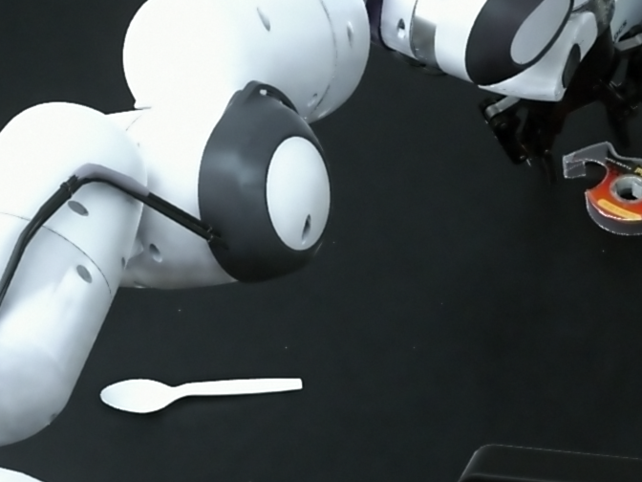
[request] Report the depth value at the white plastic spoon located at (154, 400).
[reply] 278 cm, roughly.
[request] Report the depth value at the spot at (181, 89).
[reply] 234 cm, roughly.
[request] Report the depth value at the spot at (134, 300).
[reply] 285 cm, roughly.
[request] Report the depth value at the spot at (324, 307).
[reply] 283 cm, roughly.
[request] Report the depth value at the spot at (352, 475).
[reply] 272 cm, roughly.
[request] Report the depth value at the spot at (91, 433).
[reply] 277 cm, roughly.
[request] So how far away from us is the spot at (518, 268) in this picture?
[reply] Its depth is about 285 cm.
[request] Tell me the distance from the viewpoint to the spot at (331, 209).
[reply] It's about 232 cm away.
